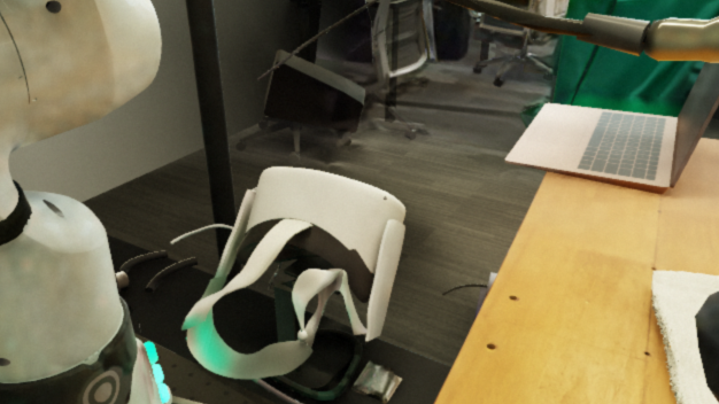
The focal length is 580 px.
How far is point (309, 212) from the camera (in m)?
0.577
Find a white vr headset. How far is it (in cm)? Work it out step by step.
Location: (304, 196)
Edges: (257, 378), (353, 180)
Apparent span = sqrt((353 - 257)**2 + (378 - 180)**2) = 220 px
Physical span ~ 20.5 cm
Distance from the camera = focal length * physical span / apparent span = 580 * 20.5 / 220 = 54.0 cm
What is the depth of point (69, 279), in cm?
36.4
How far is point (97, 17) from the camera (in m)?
0.327
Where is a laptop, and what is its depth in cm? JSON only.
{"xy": [587, 148], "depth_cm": 88.2}
